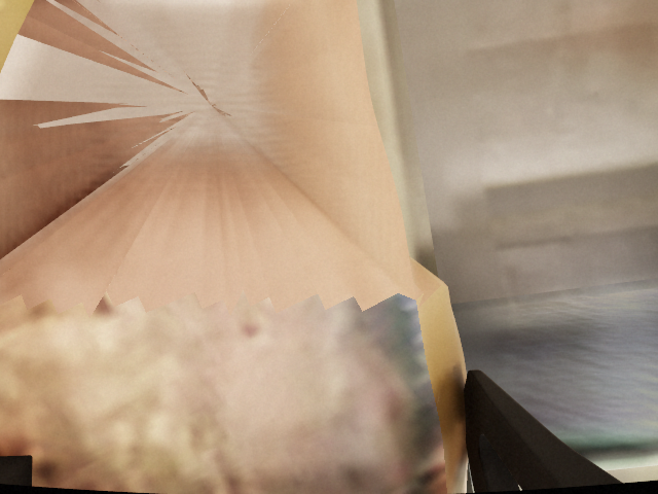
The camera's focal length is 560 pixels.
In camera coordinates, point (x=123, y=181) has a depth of 11.0 cm.
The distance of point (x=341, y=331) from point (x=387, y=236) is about 2.2 cm.
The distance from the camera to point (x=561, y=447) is 10.2 cm.
